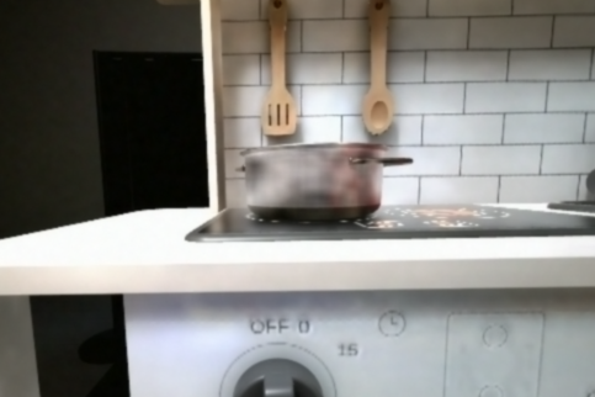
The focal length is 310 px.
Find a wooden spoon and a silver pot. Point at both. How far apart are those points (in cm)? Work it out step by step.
Wooden spoon: pixel (383, 99), depth ≈ 35.3 cm
Silver pot: pixel (349, 186), depth ≈ 21.1 cm
Difference in the image plane ≈ 13.9 cm
Depth difference = 35.3 - 21.1 = 14.2 cm
Straight-line distance = √(difference in the image plane² + depth difference²) = √(13.9² + 14.2²) = 19.9 cm
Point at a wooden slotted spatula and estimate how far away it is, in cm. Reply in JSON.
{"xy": [277, 59], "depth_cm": 35.2}
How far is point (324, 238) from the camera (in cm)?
16.3
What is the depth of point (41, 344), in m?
1.167
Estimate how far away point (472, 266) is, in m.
0.121
